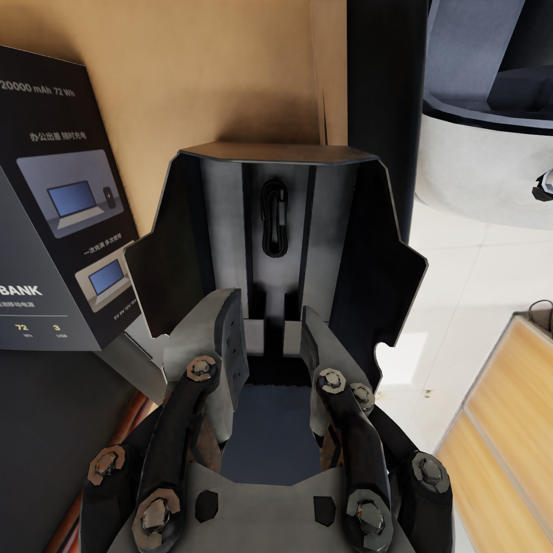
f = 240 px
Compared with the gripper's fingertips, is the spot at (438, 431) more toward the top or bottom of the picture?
The spot at (438, 431) is nearer the bottom of the picture than the gripper's fingertips.
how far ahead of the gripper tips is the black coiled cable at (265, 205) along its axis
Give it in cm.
8.4 cm along the approach axis.
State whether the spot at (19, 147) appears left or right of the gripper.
left
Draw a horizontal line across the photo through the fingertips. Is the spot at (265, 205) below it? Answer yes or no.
No.
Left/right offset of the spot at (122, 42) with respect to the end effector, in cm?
Something like 9.3 cm left.
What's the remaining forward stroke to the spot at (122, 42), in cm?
10.3 cm.
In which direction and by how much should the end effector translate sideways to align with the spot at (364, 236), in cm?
Maybe 4.8 cm right.
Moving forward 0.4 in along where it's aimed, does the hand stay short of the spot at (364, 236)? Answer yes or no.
yes
